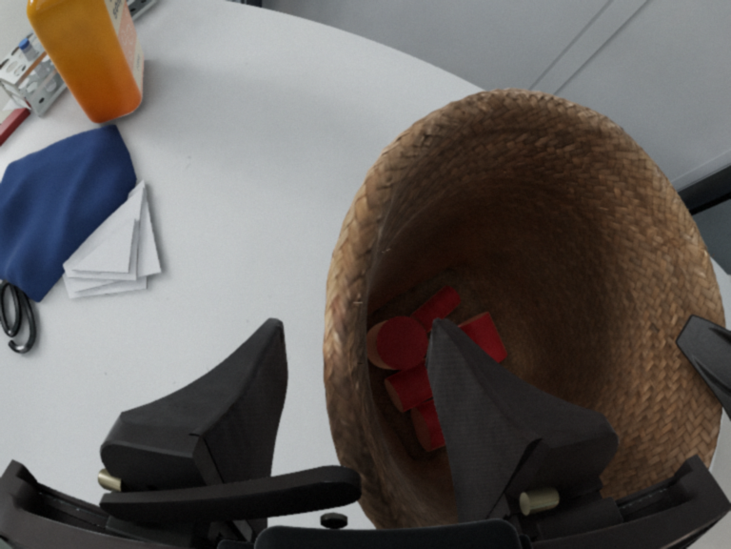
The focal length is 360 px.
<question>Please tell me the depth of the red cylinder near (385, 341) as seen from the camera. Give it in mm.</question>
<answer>about 294 mm</answer>
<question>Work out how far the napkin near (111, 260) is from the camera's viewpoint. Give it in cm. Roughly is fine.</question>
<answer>about 29 cm</answer>
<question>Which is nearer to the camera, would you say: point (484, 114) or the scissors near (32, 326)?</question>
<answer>point (484, 114)</answer>
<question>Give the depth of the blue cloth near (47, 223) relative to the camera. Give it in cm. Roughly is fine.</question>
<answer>about 27 cm</answer>
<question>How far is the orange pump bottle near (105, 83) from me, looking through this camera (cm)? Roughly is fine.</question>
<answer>about 27 cm</answer>
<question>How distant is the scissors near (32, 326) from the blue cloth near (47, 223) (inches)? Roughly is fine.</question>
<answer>about 4 in</answer>
